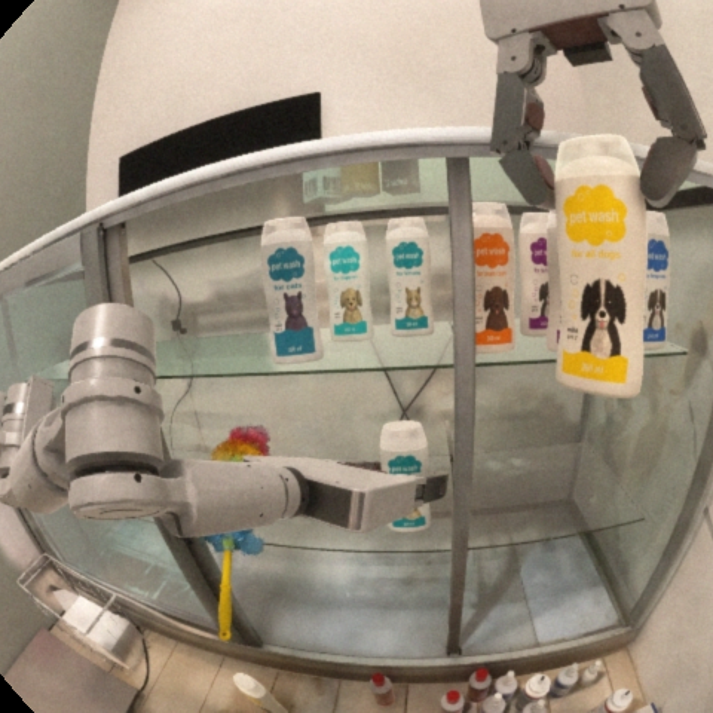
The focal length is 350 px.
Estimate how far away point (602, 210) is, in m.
0.21
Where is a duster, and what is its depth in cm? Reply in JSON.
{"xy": [242, 538], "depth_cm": 50.0}
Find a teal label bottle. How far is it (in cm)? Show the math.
Position in the image: (404, 294)
Opposite edges: (406, 217), (412, 337)
Apparent size = √((412 − 406)² + (337 − 217)²) = 120 px
Real size ≈ 19.9 cm
Distance = focal length × real size / apparent size = 350 × 19.9 / 120 = 58.0 cm
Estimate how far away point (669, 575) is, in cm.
47.1
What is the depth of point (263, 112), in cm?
77.8
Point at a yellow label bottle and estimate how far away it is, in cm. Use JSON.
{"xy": [603, 324], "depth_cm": 22.9}
